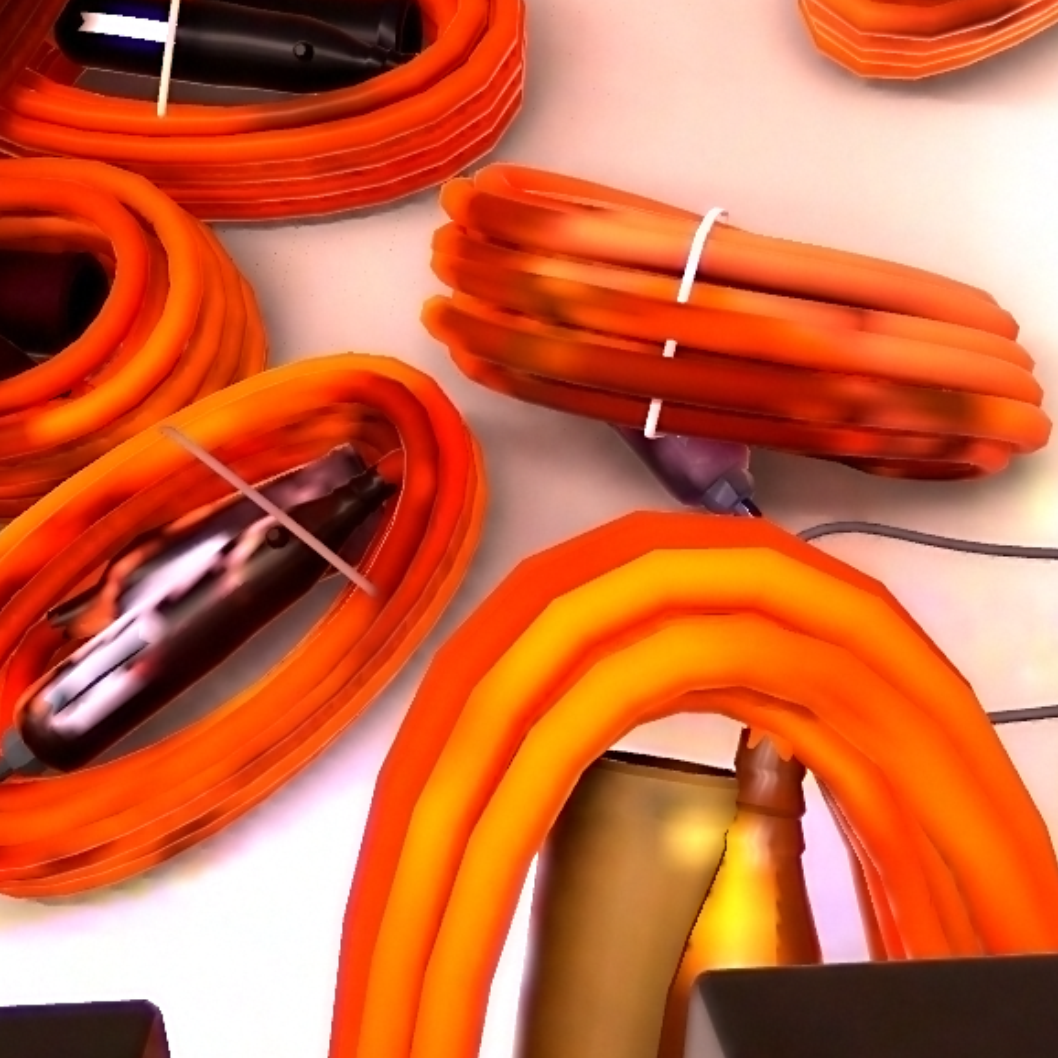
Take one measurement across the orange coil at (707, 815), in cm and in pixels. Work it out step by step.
True span ≈ 7.9 cm
Edge pixels: (327, 1056), (951, 661)
Apparent span = √((951 - 327)² + (1056 - 661)²) = 739 px
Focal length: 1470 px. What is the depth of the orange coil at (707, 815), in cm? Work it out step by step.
Distance = focal length · true span / apparent span = 1470 · 7.9 / 739 = 15.7 cm
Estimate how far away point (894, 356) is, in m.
0.277
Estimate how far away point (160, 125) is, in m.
0.339
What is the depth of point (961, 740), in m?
0.151
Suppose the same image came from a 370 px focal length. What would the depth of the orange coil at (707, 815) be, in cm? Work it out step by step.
Distance = focal length · true span / apparent span = 370 · 7.9 / 739 = 4.0 cm
